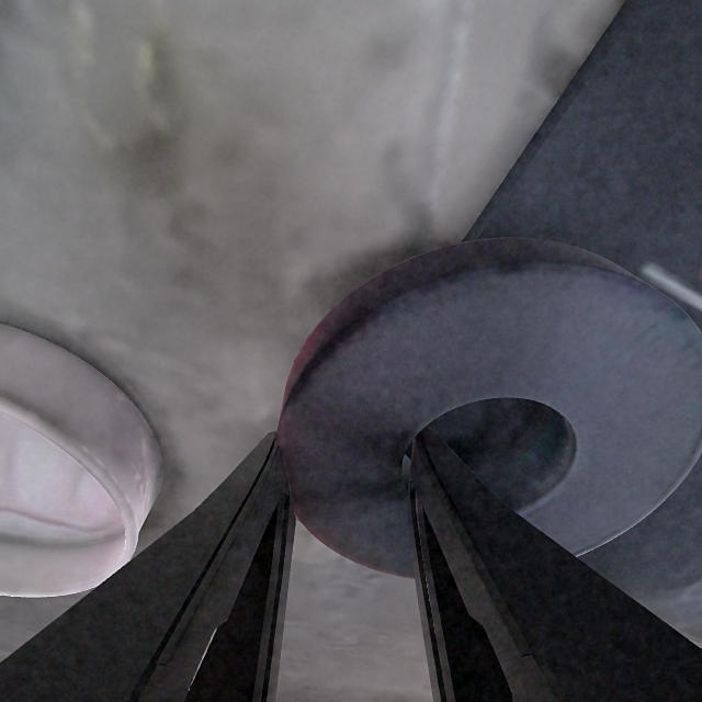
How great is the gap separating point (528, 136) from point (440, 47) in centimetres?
2.6

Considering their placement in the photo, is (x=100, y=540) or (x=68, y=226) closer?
(x=68, y=226)

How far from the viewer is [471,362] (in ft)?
0.26

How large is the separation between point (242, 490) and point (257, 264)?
60 millimetres

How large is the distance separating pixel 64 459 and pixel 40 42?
4.63 inches

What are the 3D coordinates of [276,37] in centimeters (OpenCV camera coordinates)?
(-1.5, -6.2, 8.1)

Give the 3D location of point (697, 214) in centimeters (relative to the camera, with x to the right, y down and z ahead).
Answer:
(7.7, -3.0, 9.2)

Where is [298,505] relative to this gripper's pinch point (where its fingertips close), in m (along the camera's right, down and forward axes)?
(-0.012, 0.013, 0.001)

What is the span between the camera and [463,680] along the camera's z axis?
0.07 meters

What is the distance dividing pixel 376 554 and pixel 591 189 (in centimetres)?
10.4

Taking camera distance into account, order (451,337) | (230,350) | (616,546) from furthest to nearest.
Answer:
(616,546) > (230,350) > (451,337)

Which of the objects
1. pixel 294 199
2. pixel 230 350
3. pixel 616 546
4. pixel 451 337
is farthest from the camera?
pixel 616 546

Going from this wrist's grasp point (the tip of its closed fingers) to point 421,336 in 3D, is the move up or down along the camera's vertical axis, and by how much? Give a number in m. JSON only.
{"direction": "up", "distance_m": 0.027}

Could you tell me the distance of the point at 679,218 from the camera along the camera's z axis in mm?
92

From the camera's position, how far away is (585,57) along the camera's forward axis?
0.08 metres

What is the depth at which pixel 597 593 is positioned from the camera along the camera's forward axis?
46mm

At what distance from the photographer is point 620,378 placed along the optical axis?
0.08m

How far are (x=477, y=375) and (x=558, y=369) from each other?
1.6cm

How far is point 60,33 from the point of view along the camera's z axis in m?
0.08

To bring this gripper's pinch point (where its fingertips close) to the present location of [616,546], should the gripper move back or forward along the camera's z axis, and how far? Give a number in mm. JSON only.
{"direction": "forward", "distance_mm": 61}

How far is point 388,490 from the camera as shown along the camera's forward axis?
3.86 inches

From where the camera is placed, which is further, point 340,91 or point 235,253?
point 235,253

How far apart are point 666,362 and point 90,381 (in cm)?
14.5

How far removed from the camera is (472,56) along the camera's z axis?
82 mm

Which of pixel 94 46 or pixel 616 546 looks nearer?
pixel 94 46

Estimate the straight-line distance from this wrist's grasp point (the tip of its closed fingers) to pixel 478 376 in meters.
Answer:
0.04

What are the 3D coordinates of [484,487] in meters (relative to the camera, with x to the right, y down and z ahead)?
(0.023, 0.023, 0.070)
